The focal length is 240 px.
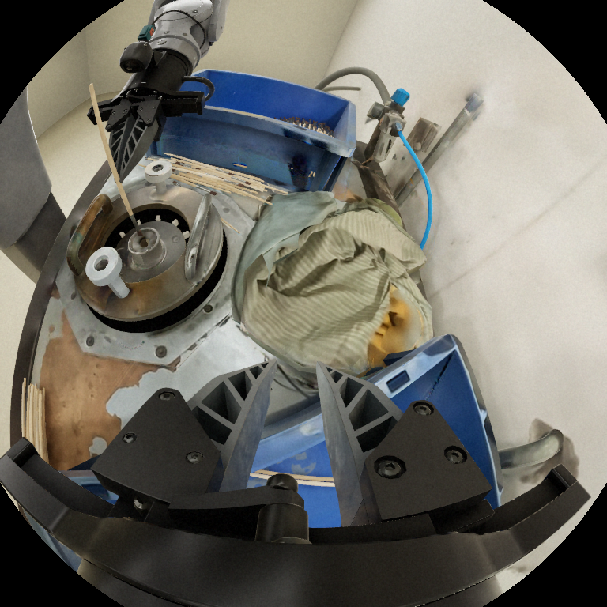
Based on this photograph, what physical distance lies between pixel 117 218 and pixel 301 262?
0.274 metres

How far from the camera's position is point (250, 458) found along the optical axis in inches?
2.48

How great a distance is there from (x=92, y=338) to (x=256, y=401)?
11.48 inches

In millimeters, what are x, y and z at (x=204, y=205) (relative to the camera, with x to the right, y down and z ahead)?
(-117, -116, 253)

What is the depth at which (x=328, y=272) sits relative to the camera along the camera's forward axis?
0.308 meters

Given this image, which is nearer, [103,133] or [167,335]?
[103,133]

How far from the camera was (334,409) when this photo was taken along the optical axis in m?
0.069

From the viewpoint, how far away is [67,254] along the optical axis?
18.5 cm

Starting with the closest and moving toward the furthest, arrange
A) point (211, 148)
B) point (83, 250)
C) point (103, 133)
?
point (103, 133), point (83, 250), point (211, 148)

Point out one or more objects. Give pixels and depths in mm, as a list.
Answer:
- thin wooden sticks (207,177): 357 mm
- paintbrush (129,210): 203 mm
- olive striped cloth (350,273): 309 mm
- blue air hose (420,164): 351 mm
- grey green plain cloth (309,209): 354 mm

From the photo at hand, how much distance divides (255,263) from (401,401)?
0.253 m

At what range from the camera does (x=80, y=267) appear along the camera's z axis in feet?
0.684

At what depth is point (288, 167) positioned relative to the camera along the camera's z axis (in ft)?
1.251

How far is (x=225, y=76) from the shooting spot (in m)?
0.409

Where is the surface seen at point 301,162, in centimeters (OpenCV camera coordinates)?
(-0.3, -24.1, 36.7)

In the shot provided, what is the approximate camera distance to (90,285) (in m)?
0.213

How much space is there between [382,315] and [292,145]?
301mm

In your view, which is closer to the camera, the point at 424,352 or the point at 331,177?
the point at 424,352
